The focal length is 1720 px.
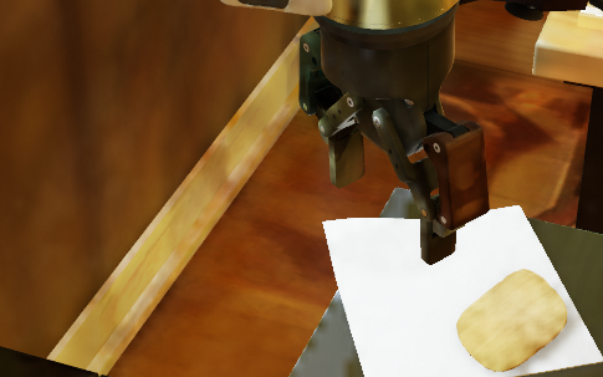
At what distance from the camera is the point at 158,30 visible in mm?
2234

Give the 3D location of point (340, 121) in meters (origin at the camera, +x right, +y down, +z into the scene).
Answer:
(0.022, -0.039, 1.004)

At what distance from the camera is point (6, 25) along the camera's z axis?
185.5 centimetres

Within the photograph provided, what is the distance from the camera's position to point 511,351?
1.206 metres

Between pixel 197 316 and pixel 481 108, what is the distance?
0.658m

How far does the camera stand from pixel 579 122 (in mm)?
2720

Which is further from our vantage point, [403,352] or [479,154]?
[403,352]

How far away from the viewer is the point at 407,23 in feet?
2.933

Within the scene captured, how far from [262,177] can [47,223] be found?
1.976 feet

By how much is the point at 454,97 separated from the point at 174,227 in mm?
593

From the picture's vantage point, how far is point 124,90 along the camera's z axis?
217.9 cm

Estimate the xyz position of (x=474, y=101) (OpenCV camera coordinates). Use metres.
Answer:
(0.277, -0.140, 2.767)

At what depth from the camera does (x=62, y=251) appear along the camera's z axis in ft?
6.952

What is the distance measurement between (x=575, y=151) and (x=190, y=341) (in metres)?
0.717

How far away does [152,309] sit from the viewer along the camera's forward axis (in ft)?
7.730

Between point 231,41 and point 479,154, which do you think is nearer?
point 479,154

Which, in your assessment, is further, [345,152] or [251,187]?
[251,187]
